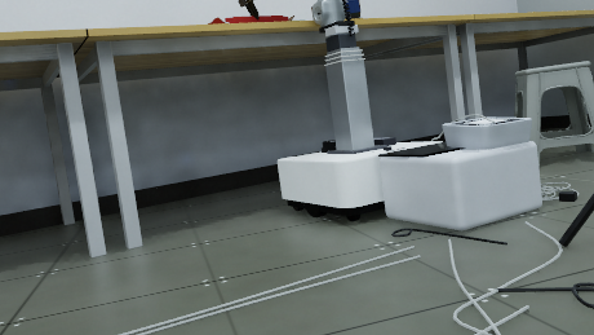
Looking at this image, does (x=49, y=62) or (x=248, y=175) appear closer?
(x=49, y=62)

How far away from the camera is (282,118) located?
3.436 m

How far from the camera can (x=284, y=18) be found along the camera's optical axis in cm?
226.2

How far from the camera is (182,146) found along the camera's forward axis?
3.121 m

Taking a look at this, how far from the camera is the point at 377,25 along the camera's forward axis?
7.865 ft

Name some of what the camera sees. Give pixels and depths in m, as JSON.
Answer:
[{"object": "stool", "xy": [530, 105], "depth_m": 2.551}, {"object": "white rounded box", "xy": [408, 188], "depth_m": 1.739}, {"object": "small white box", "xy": [465, 129], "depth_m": 1.681}]

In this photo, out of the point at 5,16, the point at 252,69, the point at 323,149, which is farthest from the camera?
the point at 252,69

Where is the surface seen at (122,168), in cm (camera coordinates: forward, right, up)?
(194.1, -61.5, -0.4)

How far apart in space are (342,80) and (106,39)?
33.73 inches

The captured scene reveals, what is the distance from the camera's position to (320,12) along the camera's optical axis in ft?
7.034

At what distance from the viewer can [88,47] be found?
1.993m

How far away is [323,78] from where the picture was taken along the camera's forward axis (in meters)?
3.583

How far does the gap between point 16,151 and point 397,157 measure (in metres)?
1.934

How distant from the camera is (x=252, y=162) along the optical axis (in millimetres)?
3340

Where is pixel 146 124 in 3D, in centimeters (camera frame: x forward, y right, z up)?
(301.6, -82.5, 23.4)

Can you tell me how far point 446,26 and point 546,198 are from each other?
120.0cm

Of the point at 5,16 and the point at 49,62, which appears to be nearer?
the point at 49,62

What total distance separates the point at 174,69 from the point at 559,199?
206.4 centimetres
